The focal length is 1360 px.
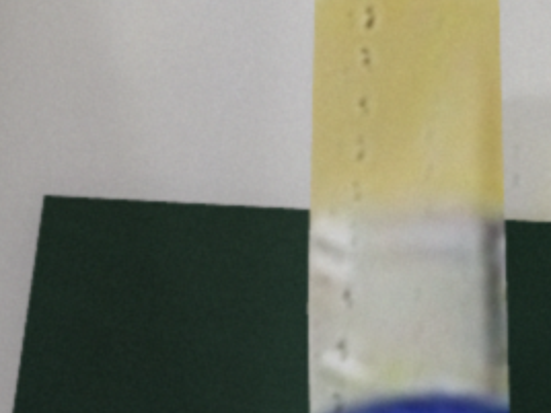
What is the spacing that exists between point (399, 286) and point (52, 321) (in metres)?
0.079

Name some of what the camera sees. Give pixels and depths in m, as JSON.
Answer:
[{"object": "blue handled paint brush", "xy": [416, 103], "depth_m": 0.205}]

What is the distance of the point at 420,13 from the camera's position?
0.212m

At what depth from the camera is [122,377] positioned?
240 mm

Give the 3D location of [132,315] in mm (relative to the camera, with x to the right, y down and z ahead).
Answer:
(-26, 20, 245)

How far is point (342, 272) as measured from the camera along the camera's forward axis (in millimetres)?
193

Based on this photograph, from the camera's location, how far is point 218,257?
0.249m

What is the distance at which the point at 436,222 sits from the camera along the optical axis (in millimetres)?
196

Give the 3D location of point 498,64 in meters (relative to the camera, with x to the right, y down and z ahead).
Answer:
(0.034, -0.022, 0.207)

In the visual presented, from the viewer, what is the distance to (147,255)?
0.818ft

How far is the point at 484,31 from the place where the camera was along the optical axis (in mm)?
210

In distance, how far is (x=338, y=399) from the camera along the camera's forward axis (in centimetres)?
18.5
